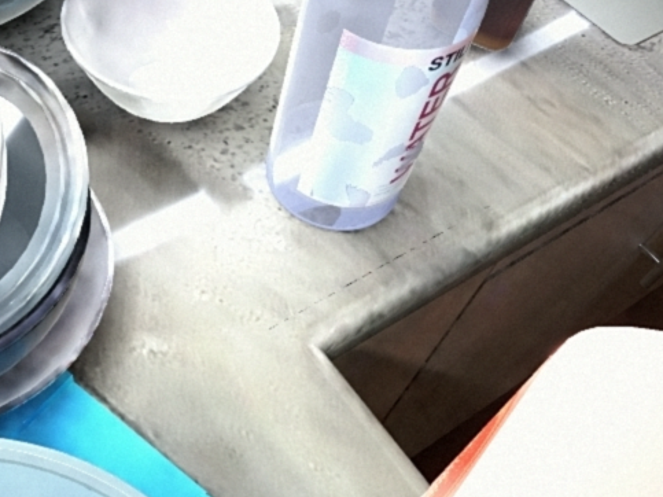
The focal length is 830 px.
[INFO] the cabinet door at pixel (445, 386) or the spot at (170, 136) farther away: The cabinet door at pixel (445, 386).
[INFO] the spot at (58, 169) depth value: 36 cm.
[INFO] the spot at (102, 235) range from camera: 41 cm.
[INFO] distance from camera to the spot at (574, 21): 65 cm.
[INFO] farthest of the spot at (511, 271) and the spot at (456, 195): The spot at (511, 271).
